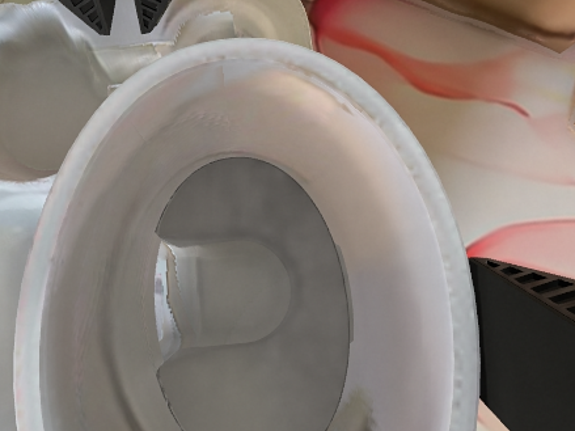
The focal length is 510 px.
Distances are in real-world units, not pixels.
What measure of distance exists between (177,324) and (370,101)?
18.1cm

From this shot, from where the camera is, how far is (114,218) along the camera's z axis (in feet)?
0.477

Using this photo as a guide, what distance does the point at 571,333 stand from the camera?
0.262 feet

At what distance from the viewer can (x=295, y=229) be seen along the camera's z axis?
0.656 feet

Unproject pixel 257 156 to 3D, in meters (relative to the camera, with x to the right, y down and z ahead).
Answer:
(-0.013, -0.025, 0.212)

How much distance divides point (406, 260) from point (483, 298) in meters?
0.030

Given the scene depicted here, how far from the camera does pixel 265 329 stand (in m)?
0.238

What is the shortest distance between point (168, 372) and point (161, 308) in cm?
7.4

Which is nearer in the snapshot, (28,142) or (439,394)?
(439,394)

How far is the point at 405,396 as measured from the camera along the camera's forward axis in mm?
136

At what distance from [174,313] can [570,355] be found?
0.204 metres

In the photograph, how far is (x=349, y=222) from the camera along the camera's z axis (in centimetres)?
18.2

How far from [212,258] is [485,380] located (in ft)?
0.557

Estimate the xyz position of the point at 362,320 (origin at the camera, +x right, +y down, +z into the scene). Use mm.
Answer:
(27, 38, 193)

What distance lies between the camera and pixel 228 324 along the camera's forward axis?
251 millimetres

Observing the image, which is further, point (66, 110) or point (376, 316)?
point (66, 110)

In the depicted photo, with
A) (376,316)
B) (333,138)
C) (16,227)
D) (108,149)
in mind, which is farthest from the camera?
(16,227)

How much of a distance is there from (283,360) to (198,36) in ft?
0.514

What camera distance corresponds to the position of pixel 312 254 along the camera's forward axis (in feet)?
0.645

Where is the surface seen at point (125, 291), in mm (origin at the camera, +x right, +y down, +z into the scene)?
(-56, 26, 173)

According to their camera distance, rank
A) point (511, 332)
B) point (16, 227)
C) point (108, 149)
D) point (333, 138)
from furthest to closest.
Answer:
point (16, 227) > point (333, 138) > point (108, 149) > point (511, 332)

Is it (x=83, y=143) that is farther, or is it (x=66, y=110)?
(x=66, y=110)

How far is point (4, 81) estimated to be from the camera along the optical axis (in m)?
0.269
